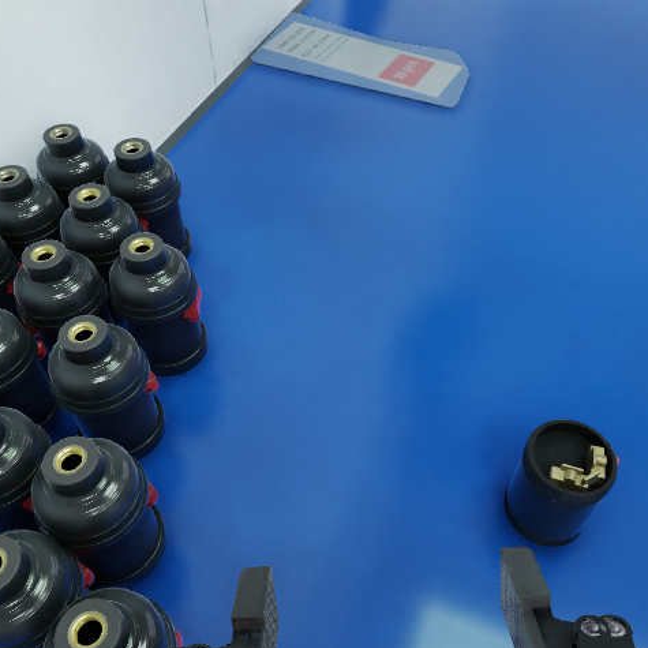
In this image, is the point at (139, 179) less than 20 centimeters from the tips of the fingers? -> no
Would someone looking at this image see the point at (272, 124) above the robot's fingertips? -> yes
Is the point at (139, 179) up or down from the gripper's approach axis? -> up
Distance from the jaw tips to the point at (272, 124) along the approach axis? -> 38.0 centimeters
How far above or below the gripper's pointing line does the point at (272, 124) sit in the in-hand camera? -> 10.0 centimeters up
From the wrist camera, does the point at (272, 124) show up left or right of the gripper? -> left
